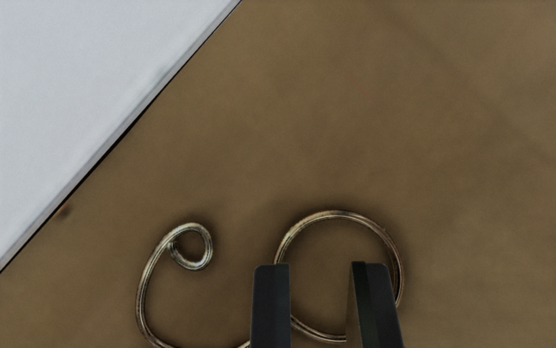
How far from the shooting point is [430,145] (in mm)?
158

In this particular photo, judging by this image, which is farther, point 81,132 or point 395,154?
point 395,154

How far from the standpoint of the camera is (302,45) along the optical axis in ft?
0.511

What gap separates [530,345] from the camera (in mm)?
164

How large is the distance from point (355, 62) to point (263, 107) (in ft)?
0.085

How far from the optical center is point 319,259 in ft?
0.527

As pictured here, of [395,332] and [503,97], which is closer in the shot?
[395,332]

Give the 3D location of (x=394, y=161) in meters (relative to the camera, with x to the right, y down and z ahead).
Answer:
(0.030, -0.003, 0.158)

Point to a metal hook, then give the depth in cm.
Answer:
(197,227), 15.7 cm

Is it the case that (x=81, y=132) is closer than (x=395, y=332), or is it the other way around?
(x=81, y=132)

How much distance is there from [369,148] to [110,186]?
0.220 ft

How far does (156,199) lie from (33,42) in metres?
0.102

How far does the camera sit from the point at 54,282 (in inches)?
6.30

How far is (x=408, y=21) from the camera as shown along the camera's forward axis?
15.4cm

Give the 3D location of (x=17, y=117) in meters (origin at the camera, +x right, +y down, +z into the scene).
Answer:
(-0.025, -0.006, 0.060)

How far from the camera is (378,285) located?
0.385 ft

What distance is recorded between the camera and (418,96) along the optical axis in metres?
0.156

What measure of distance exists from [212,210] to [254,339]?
0.187 ft
